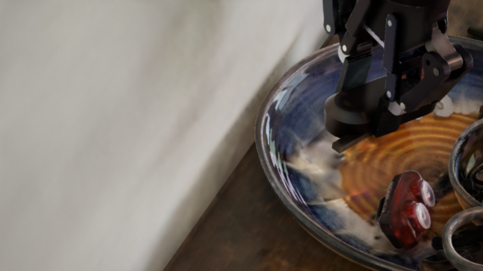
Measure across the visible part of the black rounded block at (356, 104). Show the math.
Actual size ≈ 3.9 cm
Edge pixels: (350, 87), (368, 137)
Size in the image = √((368 - 350)² + (137 - 87)²) = 53 px
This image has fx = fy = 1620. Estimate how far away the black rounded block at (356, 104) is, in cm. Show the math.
Depth = focal length × actual size / size in the image = 1620 × 3.9 / 53 = 119.2 cm
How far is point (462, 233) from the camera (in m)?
1.205
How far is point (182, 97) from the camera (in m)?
1.124
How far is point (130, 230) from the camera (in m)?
1.108
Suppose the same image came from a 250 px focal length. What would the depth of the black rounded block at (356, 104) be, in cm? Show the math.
Depth = focal length × actual size / size in the image = 250 × 3.9 / 53 = 18.4 cm
